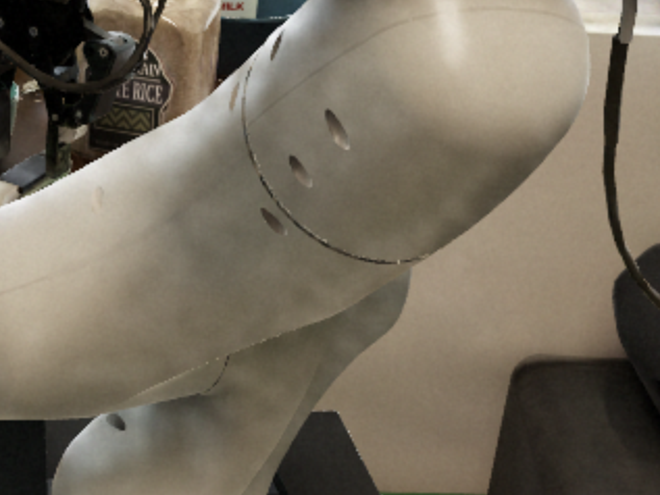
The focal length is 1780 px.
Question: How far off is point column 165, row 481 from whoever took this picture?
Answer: ~0.89 metres

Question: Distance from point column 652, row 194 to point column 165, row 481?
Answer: ~1.68 metres

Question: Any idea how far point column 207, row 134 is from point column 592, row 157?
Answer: ~1.76 metres

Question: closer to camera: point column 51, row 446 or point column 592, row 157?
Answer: point column 51, row 446

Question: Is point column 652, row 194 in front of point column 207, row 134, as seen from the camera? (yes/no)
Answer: no

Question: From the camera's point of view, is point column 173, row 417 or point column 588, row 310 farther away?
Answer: point column 588, row 310

